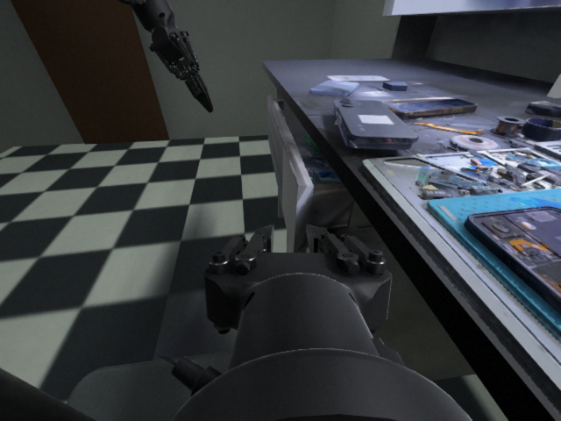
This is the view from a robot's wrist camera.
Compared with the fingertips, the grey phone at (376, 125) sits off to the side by 11.0 cm right.
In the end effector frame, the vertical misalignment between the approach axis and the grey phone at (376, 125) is 10.5 cm up.
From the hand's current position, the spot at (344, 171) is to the right.
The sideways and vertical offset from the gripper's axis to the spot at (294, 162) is 1.0 cm right and 5.9 cm up.
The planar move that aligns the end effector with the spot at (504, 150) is 25.2 cm right and 7.4 cm up.
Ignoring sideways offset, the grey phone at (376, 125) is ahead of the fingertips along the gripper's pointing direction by 9.2 cm.
